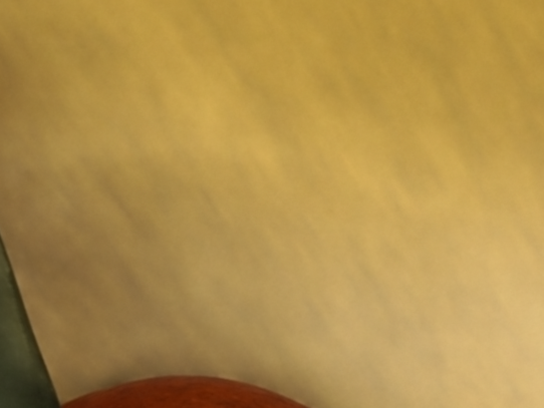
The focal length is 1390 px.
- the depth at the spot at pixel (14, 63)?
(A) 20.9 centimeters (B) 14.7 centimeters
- A
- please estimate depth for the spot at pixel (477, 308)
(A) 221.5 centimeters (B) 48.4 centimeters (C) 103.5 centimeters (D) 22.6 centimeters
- D
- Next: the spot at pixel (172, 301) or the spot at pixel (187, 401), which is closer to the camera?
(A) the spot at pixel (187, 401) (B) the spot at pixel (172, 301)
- A
